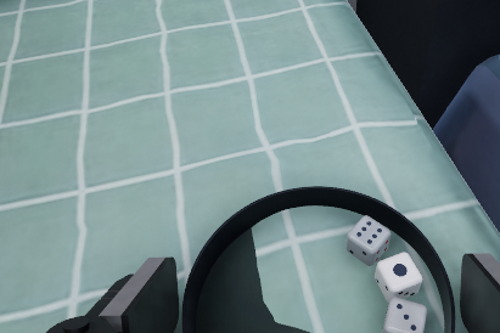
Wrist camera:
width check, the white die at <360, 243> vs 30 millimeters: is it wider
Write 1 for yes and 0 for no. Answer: 0
